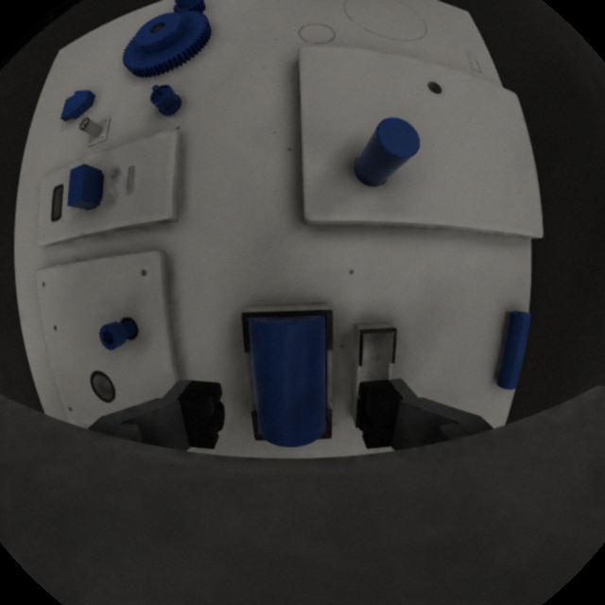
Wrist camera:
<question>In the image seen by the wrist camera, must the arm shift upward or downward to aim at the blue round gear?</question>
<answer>Nudge it up.</answer>
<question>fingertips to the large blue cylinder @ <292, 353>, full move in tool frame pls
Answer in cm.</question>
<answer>In the end effector's own frame, reaching the large blue cylinder @ <292, 353> takes a move of 0.1 centimeters right, 1.3 centimeters up and 1.3 centimeters forward.</answer>
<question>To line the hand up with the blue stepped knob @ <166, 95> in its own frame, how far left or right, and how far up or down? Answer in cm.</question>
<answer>The alignment correction needed for the blue stepped knob @ <166, 95> in the end effector's frame is 6.8 centimeters left and 14.2 centimeters up.</answer>
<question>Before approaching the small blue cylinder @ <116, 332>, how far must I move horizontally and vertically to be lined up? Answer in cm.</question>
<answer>Needs 8.3 centimeters left and 1.8 centimeters up to point at the small blue cylinder @ <116, 332>.</answer>
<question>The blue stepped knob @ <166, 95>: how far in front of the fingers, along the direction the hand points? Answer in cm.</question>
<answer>I'd say 3.4 centimeters.</answer>
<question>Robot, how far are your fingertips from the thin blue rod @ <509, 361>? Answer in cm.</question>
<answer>14.0 centimeters from the fingertips.</answer>
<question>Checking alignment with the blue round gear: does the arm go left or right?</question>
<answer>I'd say left.</answer>
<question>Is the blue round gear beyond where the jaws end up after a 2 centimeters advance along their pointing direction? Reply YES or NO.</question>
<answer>YES</answer>
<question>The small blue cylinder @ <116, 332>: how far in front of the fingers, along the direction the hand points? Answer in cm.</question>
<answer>2.0 centimeters forward.</answer>
